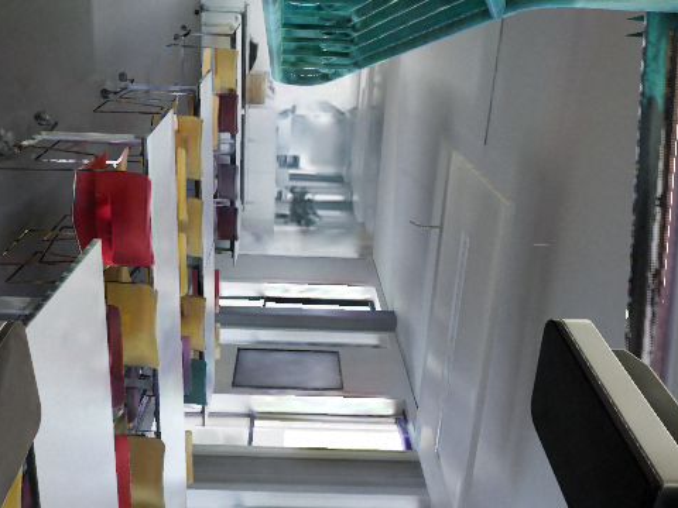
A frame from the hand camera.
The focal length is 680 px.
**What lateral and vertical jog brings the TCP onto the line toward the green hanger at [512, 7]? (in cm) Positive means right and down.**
[10, -2]

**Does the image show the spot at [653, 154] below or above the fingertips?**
above

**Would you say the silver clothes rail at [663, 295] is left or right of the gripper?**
right

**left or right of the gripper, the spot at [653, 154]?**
right

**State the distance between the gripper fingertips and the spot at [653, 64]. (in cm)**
31

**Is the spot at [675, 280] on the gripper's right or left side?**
right

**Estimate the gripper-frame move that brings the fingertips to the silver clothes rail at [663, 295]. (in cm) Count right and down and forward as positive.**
[19, 11, 19]

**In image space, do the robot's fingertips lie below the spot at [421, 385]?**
no

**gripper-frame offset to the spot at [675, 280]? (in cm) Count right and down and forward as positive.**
[19, 11, 20]

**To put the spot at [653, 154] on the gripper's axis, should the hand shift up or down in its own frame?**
down

